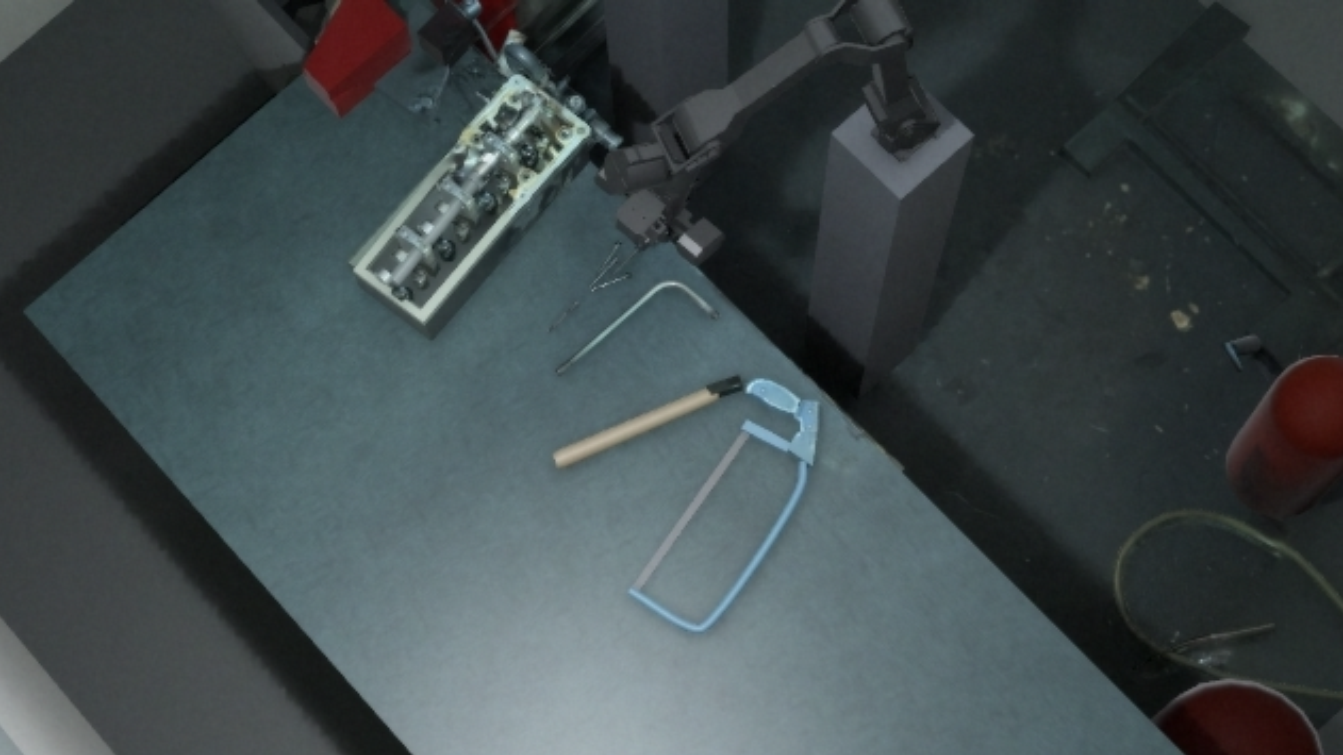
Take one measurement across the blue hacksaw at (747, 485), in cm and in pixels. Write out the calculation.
True size ≈ 35.5 cm
Endpoints: (670, 621), (798, 398)
Size in the image = sqrt((798 - 670)^2 + (621 - 398)^2) = 257 px
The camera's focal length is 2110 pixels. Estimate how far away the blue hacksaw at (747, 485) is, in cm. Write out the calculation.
Distance = focal length * true size / size in the image = 2110 * 35.5 / 257 = 291.5 cm
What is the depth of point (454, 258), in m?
2.92
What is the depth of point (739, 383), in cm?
287.8
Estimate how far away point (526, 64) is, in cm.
291.7
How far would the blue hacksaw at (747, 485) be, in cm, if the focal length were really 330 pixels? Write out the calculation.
Distance = focal length * true size / size in the image = 330 * 35.5 / 257 = 45.6 cm
